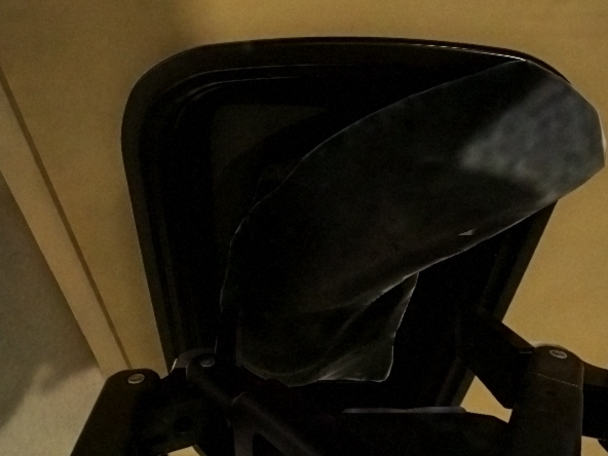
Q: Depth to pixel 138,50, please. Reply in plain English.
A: The depth is 14.8cm.
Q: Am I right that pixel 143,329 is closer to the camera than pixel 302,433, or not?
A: No.
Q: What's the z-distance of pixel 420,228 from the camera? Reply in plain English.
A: Around 12.5cm.
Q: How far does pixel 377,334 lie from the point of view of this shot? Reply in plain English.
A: I'd estimate 19.8cm.
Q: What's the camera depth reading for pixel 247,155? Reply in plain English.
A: Looks like 17.1cm.
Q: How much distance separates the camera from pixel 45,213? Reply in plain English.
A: Maybe 17.9cm.
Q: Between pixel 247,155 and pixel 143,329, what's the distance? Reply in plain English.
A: About 13.5cm apart.
